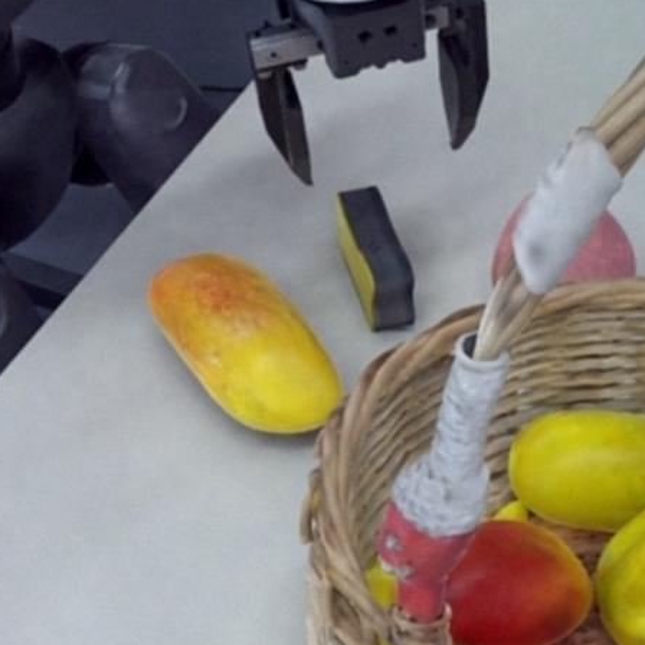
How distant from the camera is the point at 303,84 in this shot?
76.9 centimetres

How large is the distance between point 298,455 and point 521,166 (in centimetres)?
22.1

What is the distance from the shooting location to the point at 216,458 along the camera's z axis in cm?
57.0

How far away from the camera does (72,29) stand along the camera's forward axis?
2.318 m

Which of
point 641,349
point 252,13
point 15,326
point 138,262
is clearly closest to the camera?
point 641,349

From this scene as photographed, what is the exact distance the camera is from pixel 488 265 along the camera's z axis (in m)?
0.649

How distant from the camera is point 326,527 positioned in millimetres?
407

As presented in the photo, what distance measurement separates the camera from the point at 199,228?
2.237 ft

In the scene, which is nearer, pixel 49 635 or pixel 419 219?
pixel 49 635

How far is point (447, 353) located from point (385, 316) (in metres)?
0.133

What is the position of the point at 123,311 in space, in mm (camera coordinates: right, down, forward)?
(-93, -5, 640)

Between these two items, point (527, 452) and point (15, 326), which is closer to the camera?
point (527, 452)

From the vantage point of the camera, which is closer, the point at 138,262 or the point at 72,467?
the point at 72,467

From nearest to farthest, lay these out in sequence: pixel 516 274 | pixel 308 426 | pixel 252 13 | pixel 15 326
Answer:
1. pixel 516 274
2. pixel 308 426
3. pixel 15 326
4. pixel 252 13

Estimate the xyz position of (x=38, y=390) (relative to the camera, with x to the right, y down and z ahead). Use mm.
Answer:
(-126, 30, 605)

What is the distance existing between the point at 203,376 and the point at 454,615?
0.178 metres

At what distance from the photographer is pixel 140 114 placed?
3.066 feet

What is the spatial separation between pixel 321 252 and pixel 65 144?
0.295 metres

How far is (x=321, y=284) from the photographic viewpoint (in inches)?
25.43

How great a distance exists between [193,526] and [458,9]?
227 mm

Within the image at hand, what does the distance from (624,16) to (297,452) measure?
0.377 metres

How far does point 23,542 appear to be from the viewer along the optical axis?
1.786ft

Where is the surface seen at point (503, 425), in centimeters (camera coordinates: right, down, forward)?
(7.0, 4.0, 52.8)
